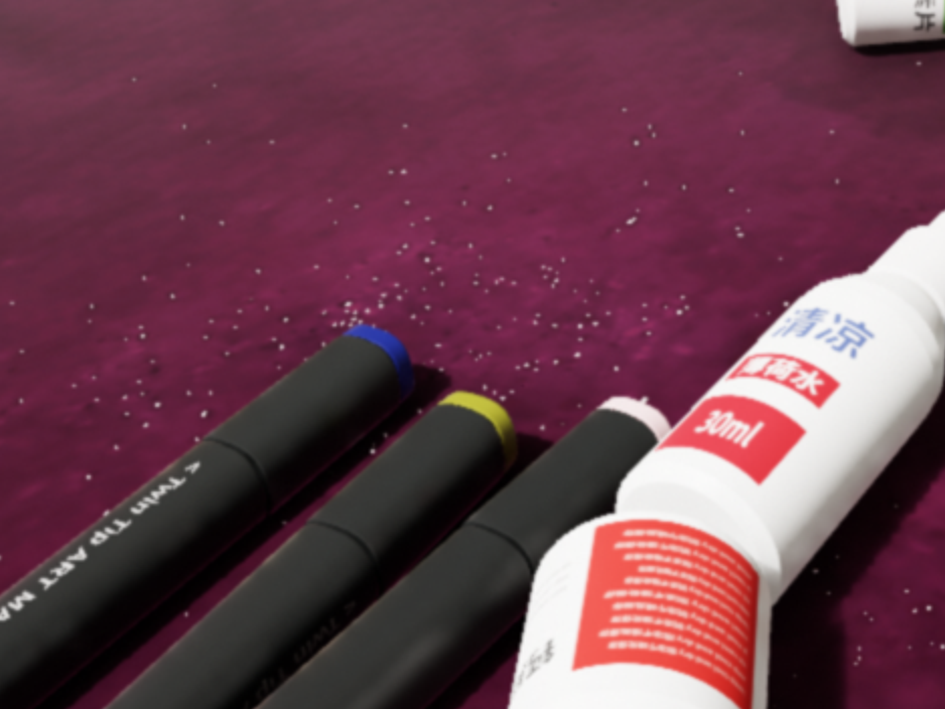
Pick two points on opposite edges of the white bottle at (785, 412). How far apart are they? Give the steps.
Physical size ≈ 2.8 cm
Endpoints: (731, 368), (872, 483)
Size in the image = √((872 − 731)² + (483 − 368)²) = 182 px
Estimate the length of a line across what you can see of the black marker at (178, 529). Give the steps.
Physical size ≈ 1.6 cm
Endpoints: (143, 485), (207, 564)
Size in the image = √((207 − 143)² + (564 − 485)²) = 102 px
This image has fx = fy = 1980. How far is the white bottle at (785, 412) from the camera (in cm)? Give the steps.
Depth = focal length × physical size ÷ size in the image = 1980 × 2.8 ÷ 182 = 30.5 cm
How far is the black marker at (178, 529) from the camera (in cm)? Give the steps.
Depth = focal length × physical size ÷ size in the image = 1980 × 1.6 ÷ 102 = 31.1 cm
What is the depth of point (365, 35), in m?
0.479
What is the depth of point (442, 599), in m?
0.283
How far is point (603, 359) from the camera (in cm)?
35.6
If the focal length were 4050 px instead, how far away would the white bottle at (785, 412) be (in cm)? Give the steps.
Depth = focal length × physical size ÷ size in the image = 4050 × 2.8 ÷ 182 = 62.3 cm
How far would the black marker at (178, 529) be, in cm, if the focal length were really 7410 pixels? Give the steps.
Depth = focal length × physical size ÷ size in the image = 7410 × 1.6 ÷ 102 = 116.2 cm
